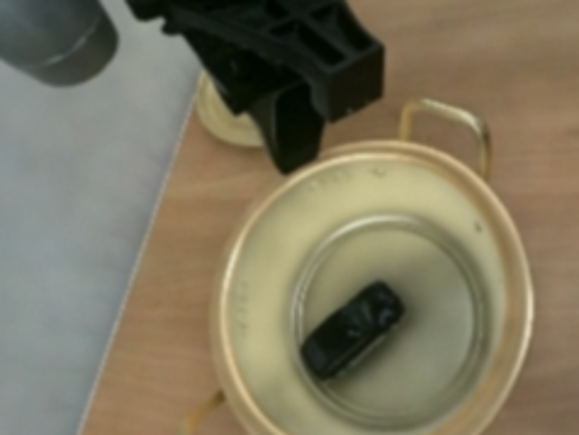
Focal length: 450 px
(1) Along the viewing direction, how far away is the black toy car located at 375,307? Give it in cm.
Solution: Approximately 26.5 centimeters
(2) Before I do anything, I need to know how wide the black toy car located at 375,307 is. Give it in cm.
Solution: Approximately 3.0 centimeters
(3) I'd like the real length of the black toy car located at 375,307, please. Give it in cm.
Solution: Approximately 6.7 centimeters
(4) Need depth of the gold pot located at 456,215 from the camera. Give it in cm.
Solution: Approximately 25.4 centimeters
(5) Find the distance between the gold pot located at 456,215 and the black toy car located at 375,307. Give it in cm.
Solution: Approximately 7.2 centimeters
